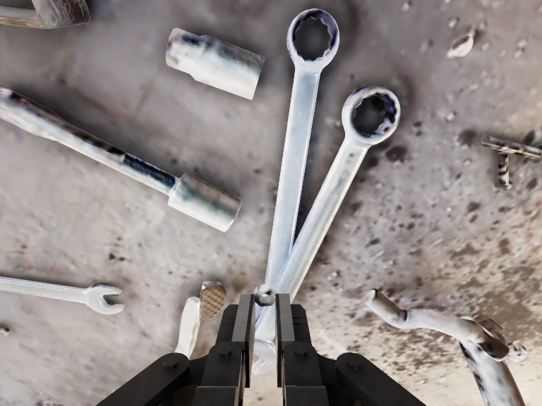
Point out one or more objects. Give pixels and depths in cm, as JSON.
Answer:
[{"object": "pedal", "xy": [190, 316], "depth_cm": 24.2}, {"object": "socket", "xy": [227, 71], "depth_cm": 15.4}, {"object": "loose nut", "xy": [259, 299], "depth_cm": 16.5}, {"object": "large silver wrench", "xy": [288, 208], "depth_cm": 20.4}]

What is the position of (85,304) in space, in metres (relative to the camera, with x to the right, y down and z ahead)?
(-0.137, 0.075, 0.254)

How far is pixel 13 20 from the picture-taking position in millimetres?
132

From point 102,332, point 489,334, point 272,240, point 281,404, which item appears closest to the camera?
point 272,240

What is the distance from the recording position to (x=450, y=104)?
7.12 inches

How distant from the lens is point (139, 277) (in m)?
0.241

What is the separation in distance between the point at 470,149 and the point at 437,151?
0.060ft

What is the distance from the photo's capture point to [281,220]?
0.208m

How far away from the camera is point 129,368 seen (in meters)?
0.290

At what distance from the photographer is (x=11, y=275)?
9.49 inches

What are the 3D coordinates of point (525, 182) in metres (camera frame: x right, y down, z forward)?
(0.149, -0.012, 0.202)

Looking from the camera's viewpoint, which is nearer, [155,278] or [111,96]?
[111,96]

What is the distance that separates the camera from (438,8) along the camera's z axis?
16.0cm

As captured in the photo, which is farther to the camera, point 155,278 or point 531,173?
point 155,278

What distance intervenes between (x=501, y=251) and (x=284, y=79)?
0.180 meters

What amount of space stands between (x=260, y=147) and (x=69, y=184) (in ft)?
0.383

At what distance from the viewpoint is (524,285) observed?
24.1cm

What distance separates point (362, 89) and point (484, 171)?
0.092 meters
